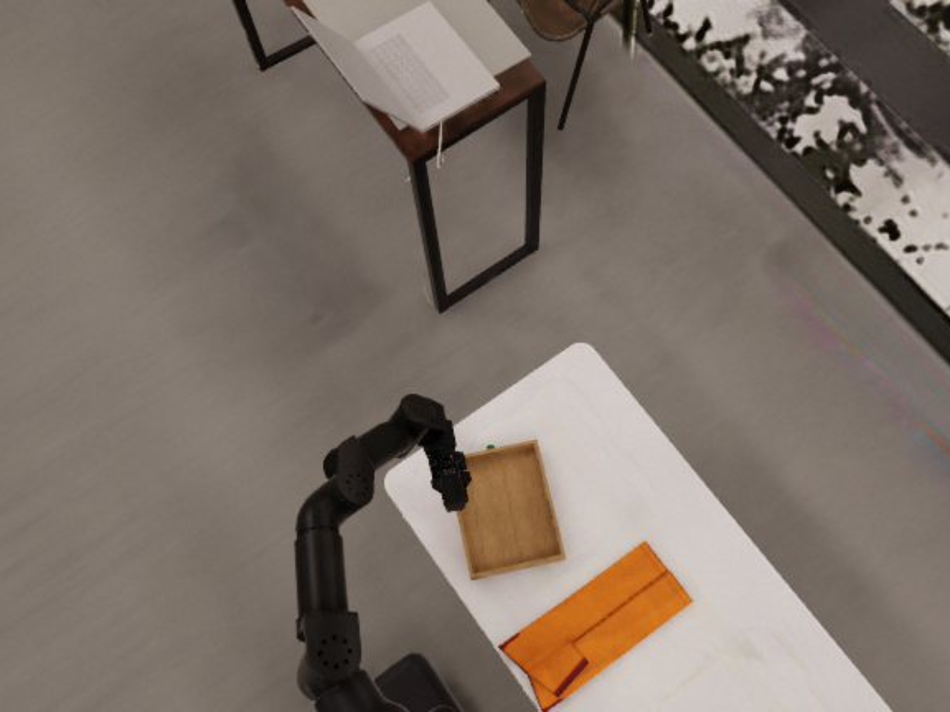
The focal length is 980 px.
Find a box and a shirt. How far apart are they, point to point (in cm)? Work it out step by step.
Box: pixel (498, 490), depth ≈ 223.8 cm
Shirt: pixel (632, 595), depth ≈ 214.7 cm
Offset across the image ≈ 36.4 cm
Depth offset = 223.8 − 214.7 = 9.1 cm
Straight-line distance = √(offset across the image² + depth offset²) = √(36.4² + 9.1²) = 37.5 cm
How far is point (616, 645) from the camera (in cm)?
211.1
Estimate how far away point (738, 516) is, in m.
2.960
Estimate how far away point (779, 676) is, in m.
2.085
